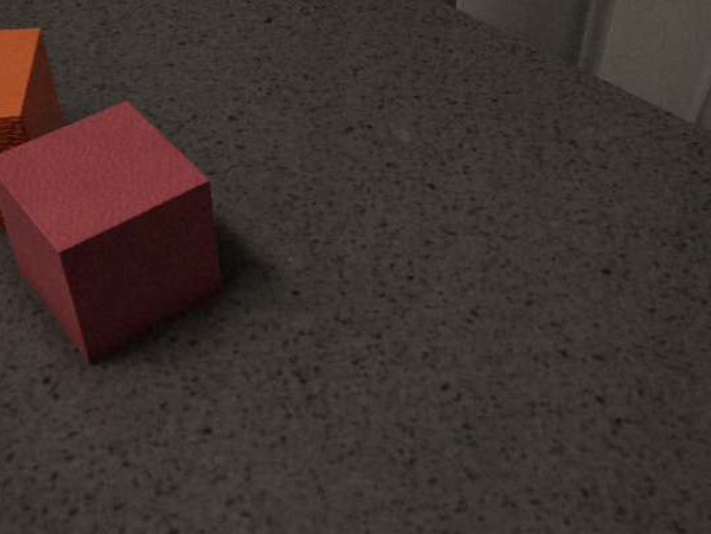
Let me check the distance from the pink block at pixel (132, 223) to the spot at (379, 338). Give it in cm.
Somewhere around 10.6 cm.

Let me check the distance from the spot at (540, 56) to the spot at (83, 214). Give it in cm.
Somewhere around 28.0 cm.

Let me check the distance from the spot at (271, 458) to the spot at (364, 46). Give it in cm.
Somewhere around 26.0 cm.

